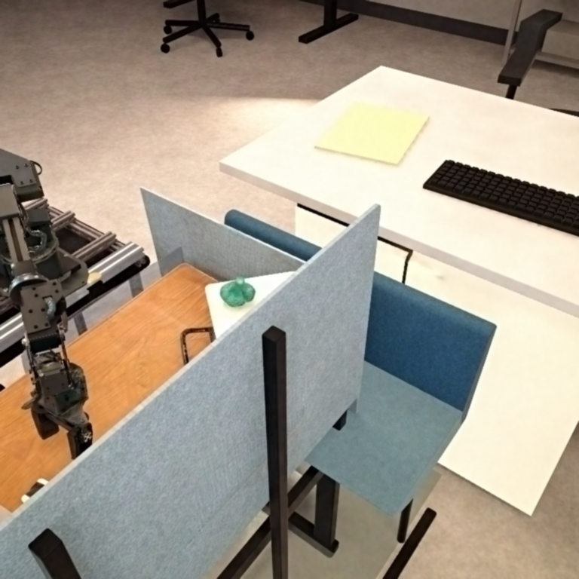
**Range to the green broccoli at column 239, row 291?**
0.94 meters

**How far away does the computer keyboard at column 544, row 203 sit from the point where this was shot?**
1.26 meters

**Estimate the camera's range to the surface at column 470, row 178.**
1.34 meters

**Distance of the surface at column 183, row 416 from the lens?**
0.64 meters

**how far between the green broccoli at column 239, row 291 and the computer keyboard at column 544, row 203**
0.71 meters

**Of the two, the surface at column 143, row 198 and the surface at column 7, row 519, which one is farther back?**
the surface at column 143, row 198

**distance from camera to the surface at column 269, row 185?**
1.38 meters

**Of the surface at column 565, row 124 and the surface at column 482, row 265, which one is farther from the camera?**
the surface at column 565, row 124

